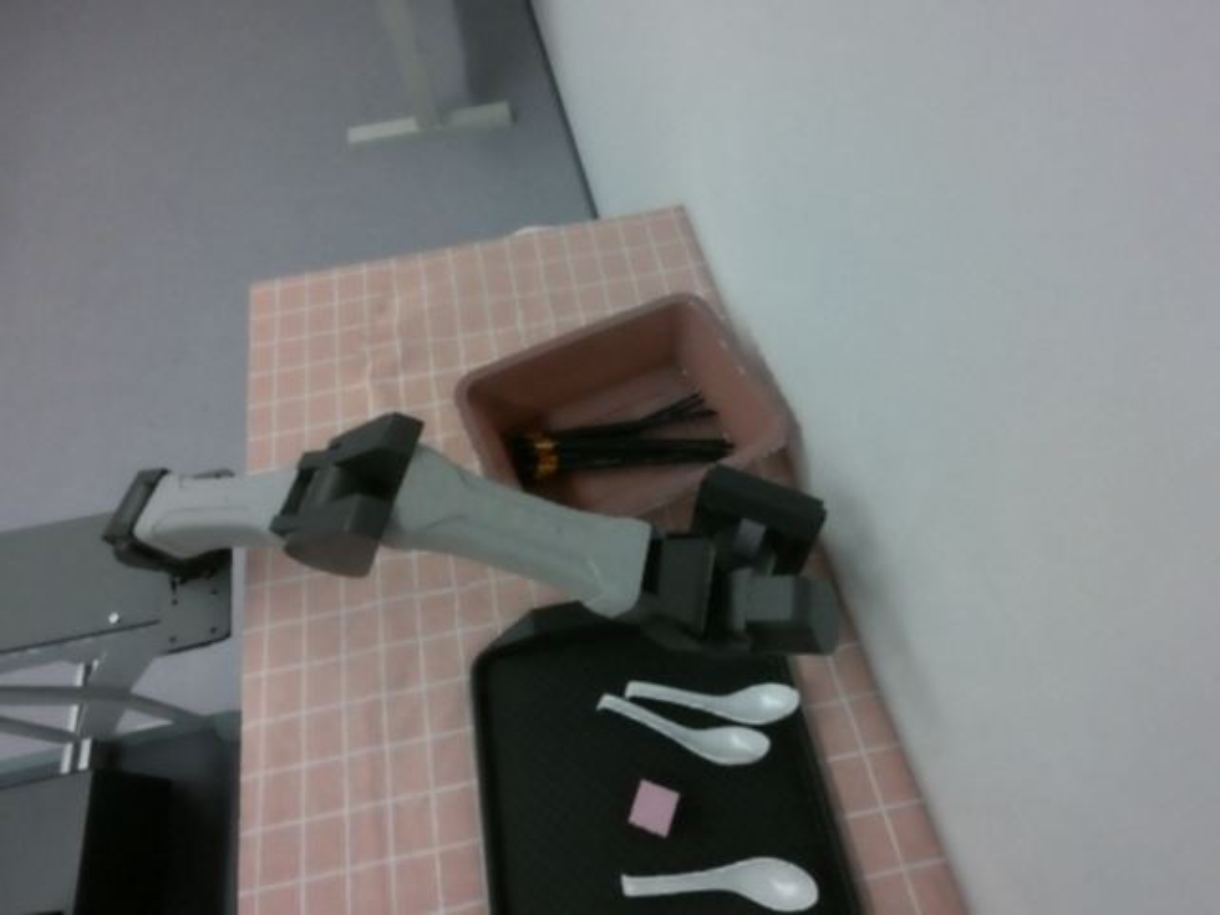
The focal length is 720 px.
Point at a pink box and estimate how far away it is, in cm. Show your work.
Position in the image: (569, 386)
Endpoints: (482, 472), (750, 362)
Apparent span = √((750 - 482)² + (472 - 362)²) = 290 px
Physical span ≈ 30.3 cm
Distance from the camera = focal length × physical span / apparent span = 720 × 30.3 / 290 = 75.2 cm
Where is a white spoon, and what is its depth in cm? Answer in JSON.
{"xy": [769, 698], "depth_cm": 67.2}
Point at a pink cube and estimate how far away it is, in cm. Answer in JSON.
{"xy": [662, 799], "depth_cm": 61.3}
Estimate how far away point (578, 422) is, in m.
0.841
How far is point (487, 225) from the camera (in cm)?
204.6
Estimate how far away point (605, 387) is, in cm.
85.9
